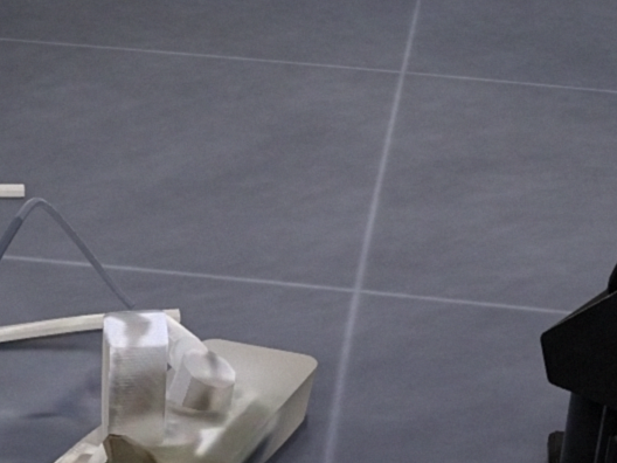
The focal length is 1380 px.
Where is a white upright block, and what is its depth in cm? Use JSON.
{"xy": [126, 395], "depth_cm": 54.3}
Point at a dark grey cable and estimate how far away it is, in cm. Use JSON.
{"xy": [60, 220], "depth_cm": 52.5}
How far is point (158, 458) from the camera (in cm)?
55.1
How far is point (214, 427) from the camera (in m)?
0.574
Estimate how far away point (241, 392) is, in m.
0.600
